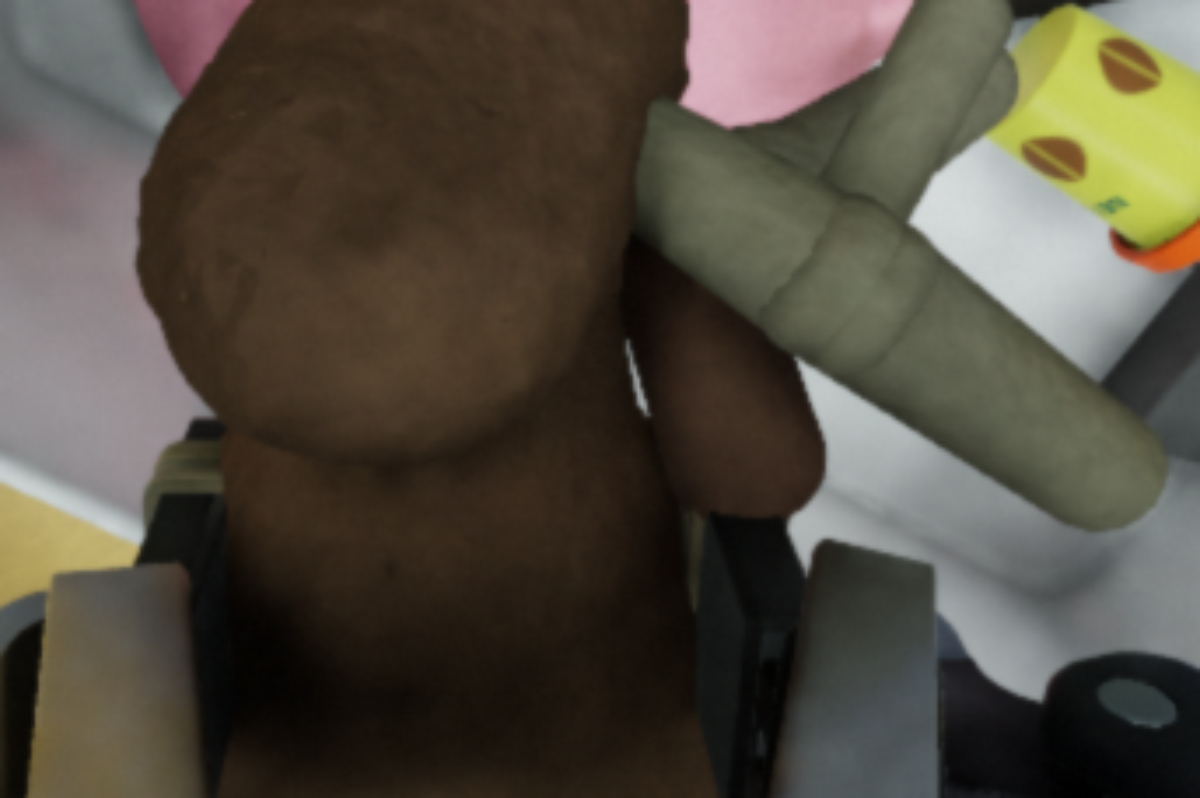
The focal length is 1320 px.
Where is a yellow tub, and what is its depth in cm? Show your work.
Pixel: (1159, 148)
Edges: (1081, 205), (1157, 49)
Size in the image = √((1157 - 1081)² + (205 - 49)²) = 174 px
True size ≈ 3.9 cm
Distance from the camera = focal length · true size / size in the image = 1320 · 3.9 / 174 = 29.6 cm
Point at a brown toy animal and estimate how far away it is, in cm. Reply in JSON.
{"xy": [467, 71], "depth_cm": 9.3}
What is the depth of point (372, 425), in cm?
9.6
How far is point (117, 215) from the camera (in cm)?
30.0
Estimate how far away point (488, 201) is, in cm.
9.1
